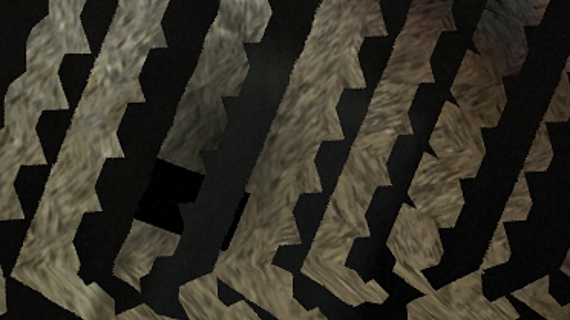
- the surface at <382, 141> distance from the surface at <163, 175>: 152 mm
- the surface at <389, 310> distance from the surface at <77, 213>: 221 mm
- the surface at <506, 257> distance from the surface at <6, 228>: 349 mm
